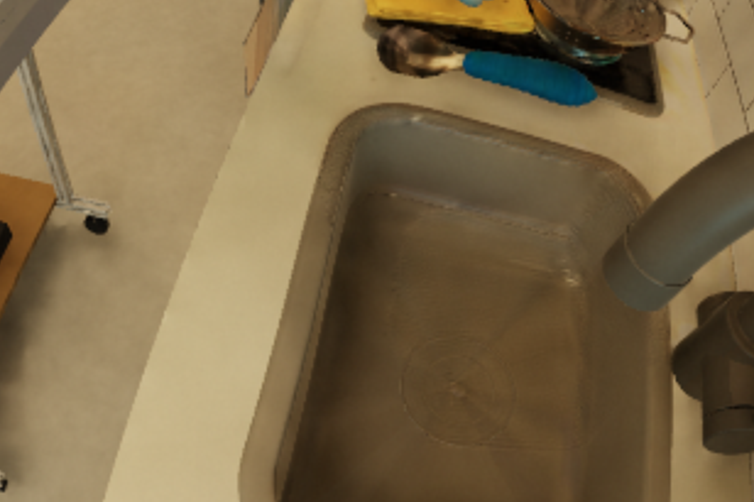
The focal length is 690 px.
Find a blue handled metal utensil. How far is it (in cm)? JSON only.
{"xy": [549, 82], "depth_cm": 37.4}
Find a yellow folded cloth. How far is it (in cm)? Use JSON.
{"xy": [395, 1], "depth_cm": 39.2}
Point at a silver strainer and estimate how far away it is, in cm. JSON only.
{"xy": [586, 18], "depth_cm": 43.0}
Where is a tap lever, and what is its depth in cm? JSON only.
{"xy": [745, 432], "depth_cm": 25.4}
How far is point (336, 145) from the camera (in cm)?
33.2
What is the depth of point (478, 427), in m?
0.351
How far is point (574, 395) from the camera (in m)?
0.369
